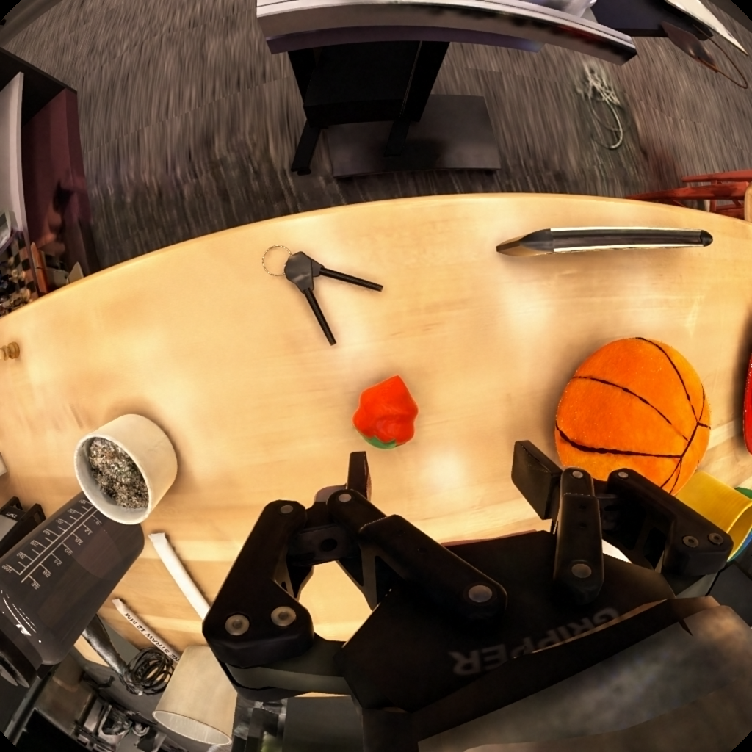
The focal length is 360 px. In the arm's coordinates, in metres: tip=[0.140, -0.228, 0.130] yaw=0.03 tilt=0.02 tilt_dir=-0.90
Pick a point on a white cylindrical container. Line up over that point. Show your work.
White cylindrical container: pixel (133, 485)
Spot straight below the gripper: (415, 410)
Error right in the image: about -0.224 m
Error up in the image: about -0.056 m
Image right, in the arm's axes = (cos(yaw), sin(yaw)) = (cos(0.03), sin(0.03)) = (1.000, 0.030)
Image up, in the arm's axes = (-sin(yaw), cos(yaw)) = (-0.030, 1.000)
Move = error right * image right + error up * image up = -0.224 * (1.000, 0.030) + (-0.056) * (-0.030, 1.000) = (-0.222, -0.063) m
Goal = tip + move = (0.140, -0.228) + (-0.222, -0.063) = (-0.082, -0.291) m
Length of the move = sqrt((-0.222)^2 + (-0.063)^2) = 0.231 m
Lined up before the move (within 0.02 m)? 0.231 >= 0.02, so no
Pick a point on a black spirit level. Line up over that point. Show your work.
Black spirit level: pixel (543, 240)
Spot straight below the gripper: (415, 410)
Error right in the image: about 0.086 m
Error up in the image: about 0.111 m
Image right, in the arm's axes = (cos(yaw), sin(yaw)) = (cos(0.03), sin(0.03)) = (1.000, 0.030)
Image up, in the arm's axes = (-sin(yaw), cos(yaw)) = (-0.030, 1.000)
Move = error right * image right + error up * image up = 0.086 * (1.000, 0.030) + 0.111 * (-0.030, 1.000) = (0.083, 0.114) m
Goal = tip + move = (0.140, -0.228) + (0.083, 0.114) = (0.223, -0.114) m
Length of the move = sqrt(0.083^2 + 0.114^2) = 0.141 m
Lined up before the move (within 0.02 m)? 0.141 >= 0.02, so no
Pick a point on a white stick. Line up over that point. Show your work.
White stick: pixel (176, 569)
Spot straight below the gripper: (415, 410)
Error right in the image: about -0.232 m
Error up in the image: about -0.172 m
Image right, in the arm's axes = (cos(yaw), sin(yaw)) = (cos(0.03), sin(0.03)) = (1.000, 0.030)
Image up, in the arm's axes = (-sin(yaw), cos(yaw)) = (-0.030, 1.000)
Move = error right * image right + error up * image up = -0.232 * (1.000, 0.030) + (-0.172) * (-0.030, 1.000) = (-0.227, -0.179) m
Goal = tip + move = (0.140, -0.228) + (-0.227, -0.179) = (-0.087, -0.407) m
Length of the move = sqrt((-0.227)^2 + (-0.179)^2) = 0.289 m
Lined up before the move (within 0.02 m)? 0.289 >= 0.02, so no
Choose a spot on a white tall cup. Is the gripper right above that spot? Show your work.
White tall cup: pixel (205, 700)
Spot straight below the gripper: (415, 410)
Error right in the image: about -0.234 m
Error up in the image: about -0.332 m
Image right, in the arm's axes = (cos(yaw), sin(yaw)) = (cos(0.03), sin(0.03)) = (1.000, 0.030)
Image up, in the arm's axes = (-sin(yaw), cos(yaw)) = (-0.030, 1.000)
Move = error right * image right + error up * image up = -0.234 * (1.000, 0.030) + (-0.332) * (-0.030, 1.000) = (-0.224, -0.339) m
Goal = tip + move = (0.140, -0.228) + (-0.224, -0.339) = (-0.084, -0.567) m
Length of the move = sqrt((-0.224)^2 + (-0.339)^2) = 0.406 m
Lined up (within 0.02 m)? 0.406 >= 0.02, so no
